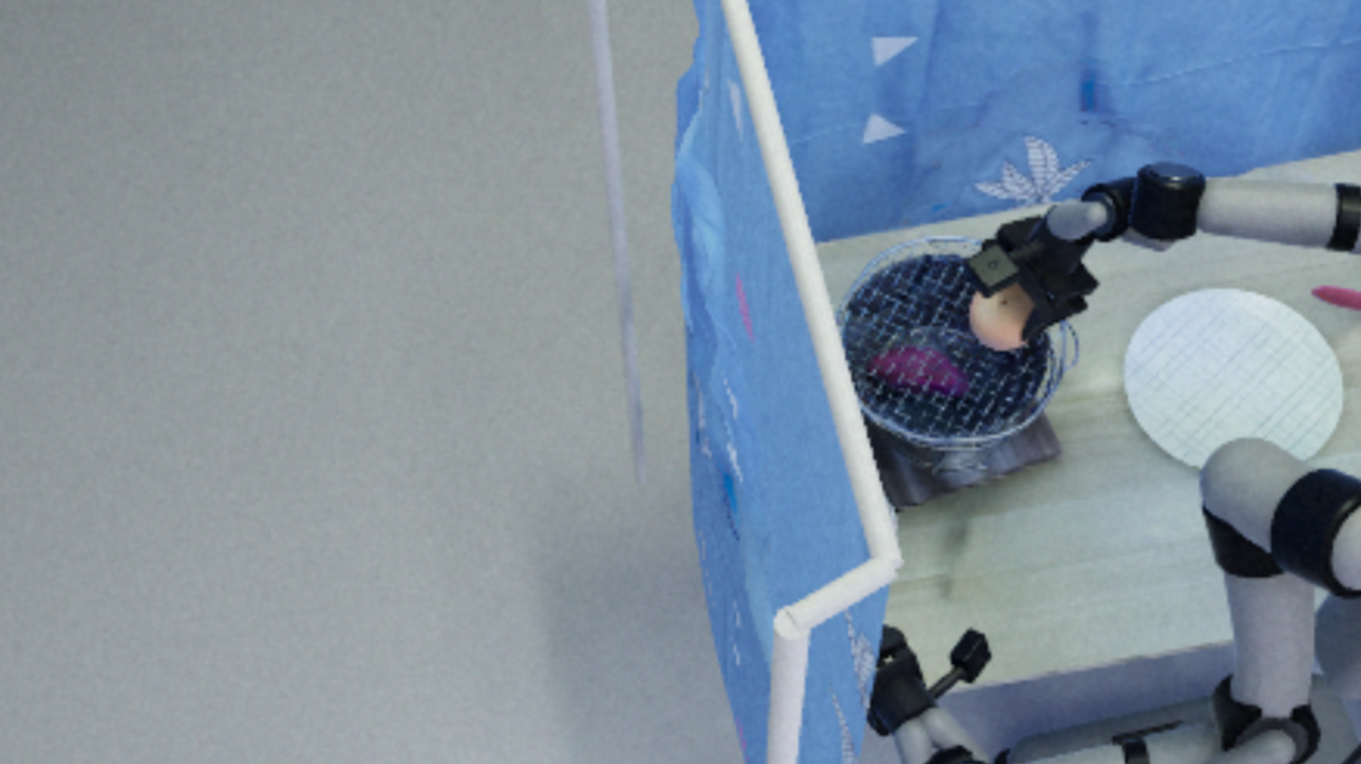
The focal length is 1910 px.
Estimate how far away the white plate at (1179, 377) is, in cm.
220.0
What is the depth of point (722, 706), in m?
2.911
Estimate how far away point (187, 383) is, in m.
3.234
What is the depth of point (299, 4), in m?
3.587
